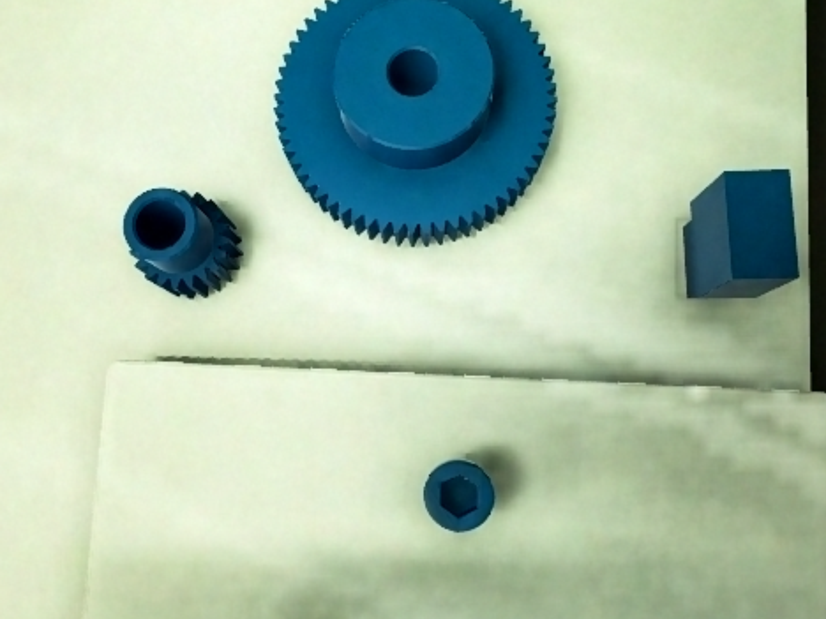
Determine whether the small blue bolt is narrower than 1 inch. Answer yes or no. -> yes
What's the camera's distance to the small blue bolt? Roughly is fine. Tell me briefly. -> I'd say 5 inches.
